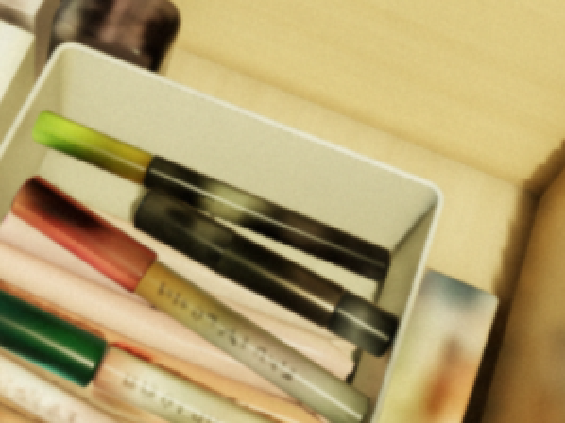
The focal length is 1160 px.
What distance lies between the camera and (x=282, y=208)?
40.6cm

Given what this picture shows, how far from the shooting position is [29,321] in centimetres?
36.6

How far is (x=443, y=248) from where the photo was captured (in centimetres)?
47.2

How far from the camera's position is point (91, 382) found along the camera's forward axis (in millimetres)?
385

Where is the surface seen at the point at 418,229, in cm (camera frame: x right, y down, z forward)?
(5.0, 0.6, 43.4)

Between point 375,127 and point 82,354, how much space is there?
18.1 cm

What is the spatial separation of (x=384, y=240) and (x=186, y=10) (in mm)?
123

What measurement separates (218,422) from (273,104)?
163 millimetres

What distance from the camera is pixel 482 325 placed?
43.6 centimetres

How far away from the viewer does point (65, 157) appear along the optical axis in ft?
1.496

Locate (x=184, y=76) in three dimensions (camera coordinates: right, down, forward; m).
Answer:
(-0.041, -0.057, 0.486)

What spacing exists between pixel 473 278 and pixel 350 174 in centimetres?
7.4

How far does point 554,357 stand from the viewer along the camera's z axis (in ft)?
1.247

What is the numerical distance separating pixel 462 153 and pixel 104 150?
0.163 meters

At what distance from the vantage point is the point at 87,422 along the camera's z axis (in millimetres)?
374

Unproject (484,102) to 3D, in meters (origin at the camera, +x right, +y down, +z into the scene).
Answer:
(0.078, -0.042, 0.458)

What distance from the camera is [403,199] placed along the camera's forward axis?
43.1 centimetres
